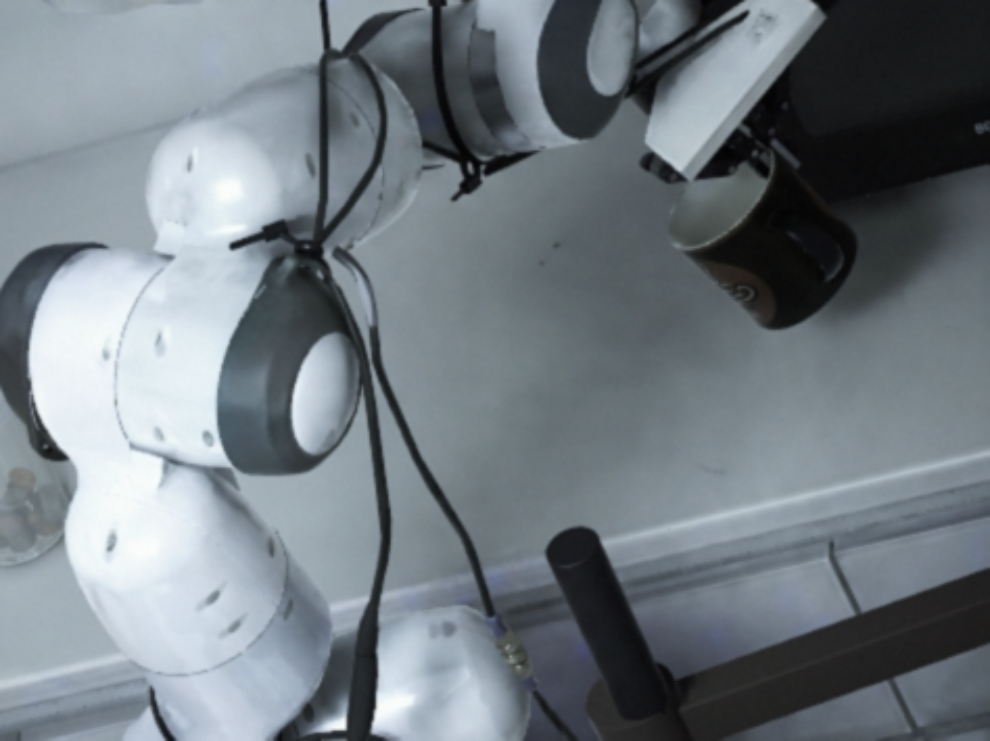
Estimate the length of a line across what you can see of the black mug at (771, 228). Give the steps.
Actual size ≈ 8.8 cm
Opposite edges: (715, 285), (812, 189)
Size in the image = √((812 − 715)² + (285 − 189)²) = 136 px
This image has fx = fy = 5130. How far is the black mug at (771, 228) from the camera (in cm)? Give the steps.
Distance = focal length × actual size / size in the image = 5130 × 8.8 / 136 = 331.9 cm
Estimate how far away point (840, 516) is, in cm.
335.9
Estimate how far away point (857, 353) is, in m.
3.427
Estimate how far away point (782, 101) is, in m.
3.290
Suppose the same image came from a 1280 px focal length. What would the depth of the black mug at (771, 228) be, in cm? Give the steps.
Distance = focal length × actual size / size in the image = 1280 × 8.8 / 136 = 82.8 cm
